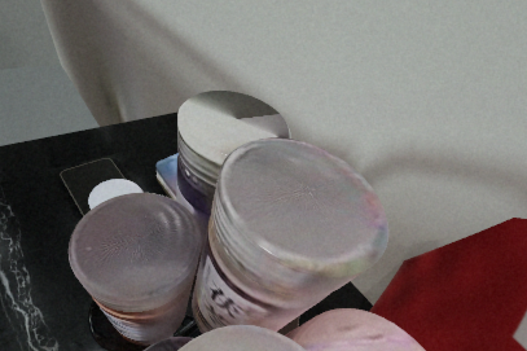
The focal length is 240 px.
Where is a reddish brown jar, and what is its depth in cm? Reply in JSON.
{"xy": [139, 260], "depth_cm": 11.1}
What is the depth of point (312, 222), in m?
0.079
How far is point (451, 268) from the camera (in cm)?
20.2
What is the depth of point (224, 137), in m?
0.119
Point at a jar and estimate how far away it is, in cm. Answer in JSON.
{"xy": [323, 209], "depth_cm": 8.3}
